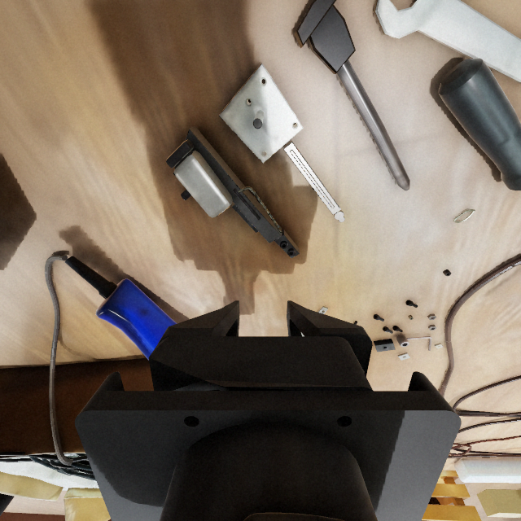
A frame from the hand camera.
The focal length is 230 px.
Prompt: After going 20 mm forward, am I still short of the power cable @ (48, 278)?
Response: Yes

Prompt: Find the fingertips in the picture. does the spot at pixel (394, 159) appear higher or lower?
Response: Higher

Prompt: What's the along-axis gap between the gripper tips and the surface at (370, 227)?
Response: Approximately 24 mm

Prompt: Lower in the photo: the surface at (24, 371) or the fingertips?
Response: The surface at (24, 371)

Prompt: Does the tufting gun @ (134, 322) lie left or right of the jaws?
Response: Left

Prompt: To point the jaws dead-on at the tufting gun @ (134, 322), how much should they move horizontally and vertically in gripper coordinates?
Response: Left by 108 mm, down by 27 mm

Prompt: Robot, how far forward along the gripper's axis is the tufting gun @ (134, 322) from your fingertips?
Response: Approximately 22 mm

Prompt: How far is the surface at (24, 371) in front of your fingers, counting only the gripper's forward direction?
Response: Approximately 109 mm

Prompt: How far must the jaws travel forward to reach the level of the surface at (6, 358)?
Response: Approximately 111 mm

